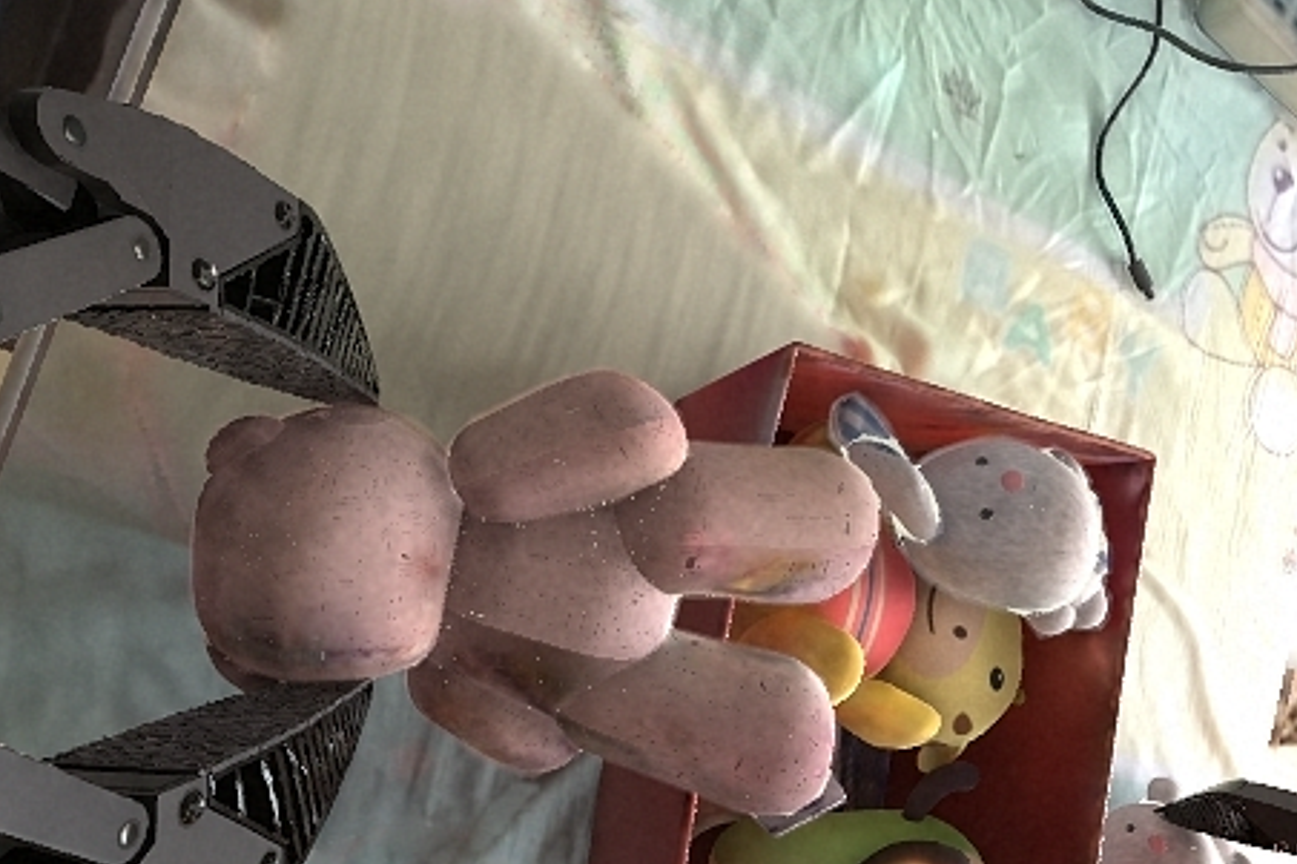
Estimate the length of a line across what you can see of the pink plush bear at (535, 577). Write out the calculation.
Actual span ~ 9.6 cm
Edges: (492, 766), (585, 367)
Span in the image = sqrt((585 - 492)**2 + (766 - 367)**2) = 410 px
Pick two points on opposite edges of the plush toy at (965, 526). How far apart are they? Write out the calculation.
Actual span ~ 7.0 cm
Edges: (947, 596), (990, 434)
Span in the image = sqrt((990 - 947)**2 + (596 - 434)**2) = 168 px
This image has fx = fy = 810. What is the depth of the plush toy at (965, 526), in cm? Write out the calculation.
Distance from the camera = focal length * actual span / span in the image = 810 * 7.0 / 168 = 33.8 cm
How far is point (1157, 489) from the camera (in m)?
0.541
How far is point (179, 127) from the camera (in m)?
0.111
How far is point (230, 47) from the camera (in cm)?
34.7
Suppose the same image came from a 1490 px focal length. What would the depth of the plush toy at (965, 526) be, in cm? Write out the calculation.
Distance from the camera = focal length * actual span / span in the image = 1490 * 7.0 / 168 = 62.1 cm
